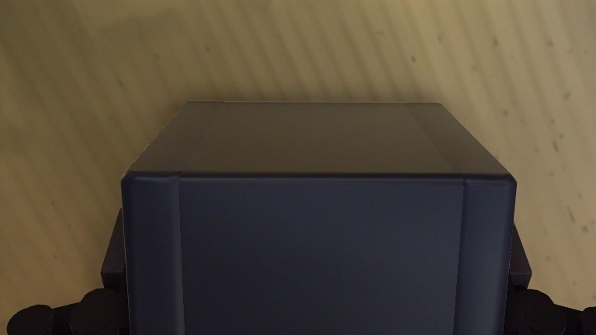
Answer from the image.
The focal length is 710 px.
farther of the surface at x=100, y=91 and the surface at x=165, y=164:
the surface at x=100, y=91
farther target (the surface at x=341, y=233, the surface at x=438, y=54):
the surface at x=438, y=54
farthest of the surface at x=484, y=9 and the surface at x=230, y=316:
the surface at x=484, y=9
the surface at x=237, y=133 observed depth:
129 mm
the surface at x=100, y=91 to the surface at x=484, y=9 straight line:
89 mm
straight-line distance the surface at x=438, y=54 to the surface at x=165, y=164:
77 mm
